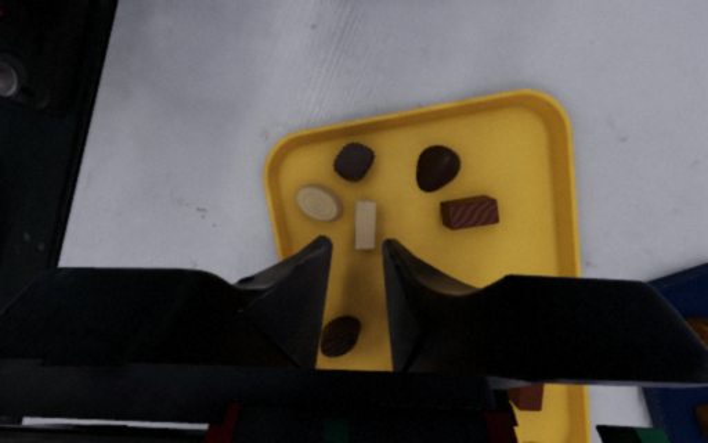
### Tell me the sideways distance I'd have to cover to line up with the dark pointed chocolate at (433, 177). Tell me briefly.
Maybe 54 mm right.

### How far forward is the dark chocolate at (347, 162), measured from the fingertips along where the gripper points? Tell me briefly.
I'd say 57 mm.

### How far across, left or right, is the dark chocolate at (347, 162) from the jaws? Tell me briefly.
9 mm left or so.

### Is the white oval chocolate at (331, 209) positioned less than 20 mm from the arm's fingertips? Yes or no?
no

### Which is more near to the fingers, point (705, 2) or point (472, 57)? Tell me briefly.
Point (472, 57), it's closer.

### What's the lateral misalignment of point (581, 3) relative to the jaws? Tell me briefly.
Maybe 153 mm right.

